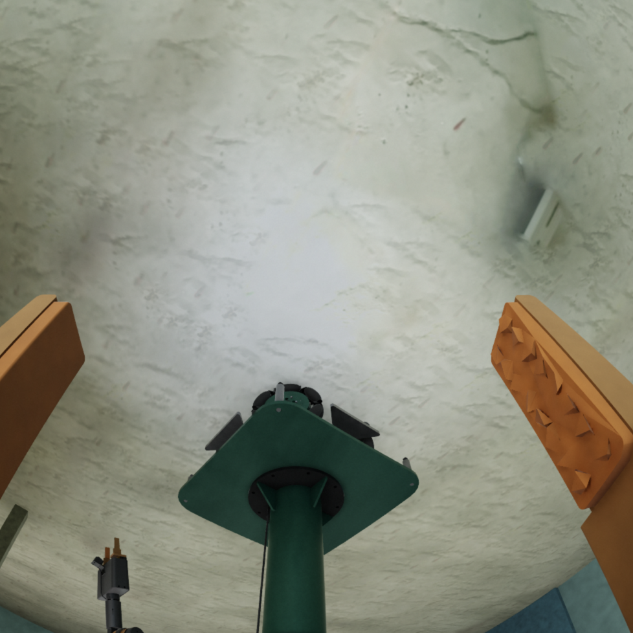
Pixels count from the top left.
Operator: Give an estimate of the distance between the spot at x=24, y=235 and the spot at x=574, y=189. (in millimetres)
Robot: approx 1495 mm
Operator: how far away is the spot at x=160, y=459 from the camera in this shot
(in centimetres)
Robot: Roughly 129.8 cm.
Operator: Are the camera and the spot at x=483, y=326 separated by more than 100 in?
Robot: no
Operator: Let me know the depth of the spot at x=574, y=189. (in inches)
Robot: Looks like 37.4 in.
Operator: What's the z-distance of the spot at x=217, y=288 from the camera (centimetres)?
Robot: Roughly 103.8 cm from the viewpoint.
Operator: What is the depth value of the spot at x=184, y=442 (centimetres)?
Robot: That's 126.3 cm.
